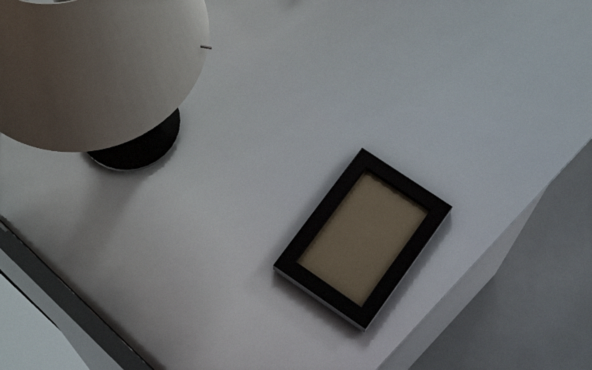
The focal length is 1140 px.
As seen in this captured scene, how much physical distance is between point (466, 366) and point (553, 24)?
2.495ft

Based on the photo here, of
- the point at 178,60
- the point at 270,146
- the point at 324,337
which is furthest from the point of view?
the point at 270,146

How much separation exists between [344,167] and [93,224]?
25.8 centimetres

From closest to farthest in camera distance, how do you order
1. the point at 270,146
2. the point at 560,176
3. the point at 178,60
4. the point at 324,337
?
the point at 178,60 → the point at 324,337 → the point at 270,146 → the point at 560,176

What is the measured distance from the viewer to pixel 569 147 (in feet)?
3.828

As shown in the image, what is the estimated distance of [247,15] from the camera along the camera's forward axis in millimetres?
1219

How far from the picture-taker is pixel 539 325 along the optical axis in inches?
72.73

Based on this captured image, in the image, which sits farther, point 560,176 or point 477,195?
point 560,176

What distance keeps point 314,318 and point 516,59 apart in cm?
35.5

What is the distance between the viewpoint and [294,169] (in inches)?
45.46

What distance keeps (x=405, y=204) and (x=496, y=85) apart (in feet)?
0.562

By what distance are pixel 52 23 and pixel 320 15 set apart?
1.493ft

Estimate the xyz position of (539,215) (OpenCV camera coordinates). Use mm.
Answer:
(412, 51, 1917)

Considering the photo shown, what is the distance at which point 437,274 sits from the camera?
1.116 m

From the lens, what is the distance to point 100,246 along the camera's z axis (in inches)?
44.21

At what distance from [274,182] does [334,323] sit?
158 mm

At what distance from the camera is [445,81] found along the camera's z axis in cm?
119.3

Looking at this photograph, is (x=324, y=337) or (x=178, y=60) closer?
(x=178, y=60)

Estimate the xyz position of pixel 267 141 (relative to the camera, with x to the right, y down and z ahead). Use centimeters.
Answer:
(-3.0, -4.5, 116.6)

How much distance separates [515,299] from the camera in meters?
1.863

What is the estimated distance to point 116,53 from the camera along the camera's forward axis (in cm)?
86.3

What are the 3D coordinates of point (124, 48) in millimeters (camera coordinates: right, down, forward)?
(-131, -104, 864)

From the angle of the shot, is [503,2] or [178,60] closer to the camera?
[178,60]
